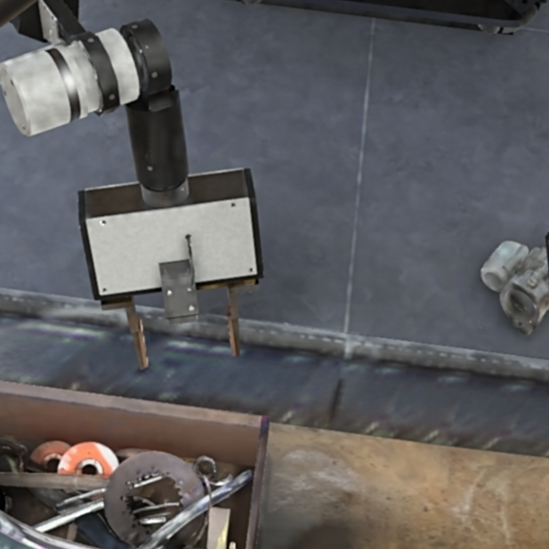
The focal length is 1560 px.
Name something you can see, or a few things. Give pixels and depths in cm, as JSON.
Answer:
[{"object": "steel clutch plate", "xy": [139, 533], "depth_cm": 147.8}, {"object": "long flat metal bar", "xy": [37, 480], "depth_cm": 149.0}, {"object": "grey metal carburetor", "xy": [530, 302], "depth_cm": 145.4}, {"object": "orange white disc", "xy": [92, 452], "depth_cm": 151.2}]

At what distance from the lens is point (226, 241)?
1.25 meters

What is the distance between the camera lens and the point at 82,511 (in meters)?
1.48

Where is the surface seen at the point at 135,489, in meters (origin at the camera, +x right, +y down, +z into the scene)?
(-0.134, 0.208, 1.501)

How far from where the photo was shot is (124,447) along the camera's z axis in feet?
5.02

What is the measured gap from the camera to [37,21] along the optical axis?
1.20m

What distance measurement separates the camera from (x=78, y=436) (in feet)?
4.99

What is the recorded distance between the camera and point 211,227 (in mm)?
1243

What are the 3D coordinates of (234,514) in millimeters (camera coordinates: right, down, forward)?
(-39, 232, 1507)

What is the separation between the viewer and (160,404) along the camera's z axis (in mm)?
1463

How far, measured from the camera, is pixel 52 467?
1.52m
